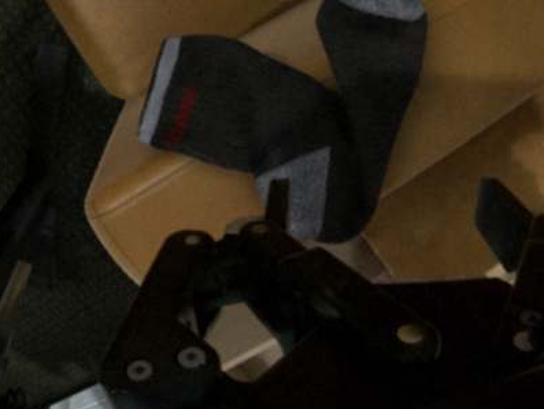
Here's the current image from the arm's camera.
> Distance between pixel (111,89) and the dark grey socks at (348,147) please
Roughly 31.8 cm in a straight line.
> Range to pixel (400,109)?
Somewhere near 23.0 cm.
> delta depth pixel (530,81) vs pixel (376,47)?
4.8 cm.
